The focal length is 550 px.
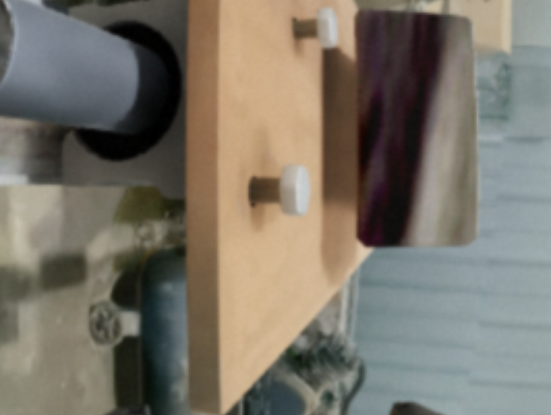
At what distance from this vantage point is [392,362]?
5.613 ft

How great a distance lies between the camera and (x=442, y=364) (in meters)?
1.66

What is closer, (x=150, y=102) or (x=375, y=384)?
(x=150, y=102)

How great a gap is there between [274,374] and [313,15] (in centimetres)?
125.1

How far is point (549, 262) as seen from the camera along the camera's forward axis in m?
1.55

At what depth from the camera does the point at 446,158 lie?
17.4 cm

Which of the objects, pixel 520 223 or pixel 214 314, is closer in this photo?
pixel 214 314

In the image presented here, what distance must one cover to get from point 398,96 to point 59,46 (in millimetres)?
120

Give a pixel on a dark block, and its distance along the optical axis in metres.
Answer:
(398, 104), 0.173 metres

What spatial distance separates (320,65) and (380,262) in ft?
5.18

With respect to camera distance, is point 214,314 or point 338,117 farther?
point 338,117

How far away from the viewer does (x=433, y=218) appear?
0.574 ft

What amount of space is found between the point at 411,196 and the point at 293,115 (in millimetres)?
53

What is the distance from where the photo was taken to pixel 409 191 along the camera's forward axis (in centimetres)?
17.4

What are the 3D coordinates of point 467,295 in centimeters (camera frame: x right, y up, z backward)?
(60.3, -28.0, -163.2)

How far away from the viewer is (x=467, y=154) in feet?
0.57

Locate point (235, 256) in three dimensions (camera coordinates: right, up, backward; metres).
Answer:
(-0.008, -0.010, -0.106)

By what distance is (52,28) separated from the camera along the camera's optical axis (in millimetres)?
78
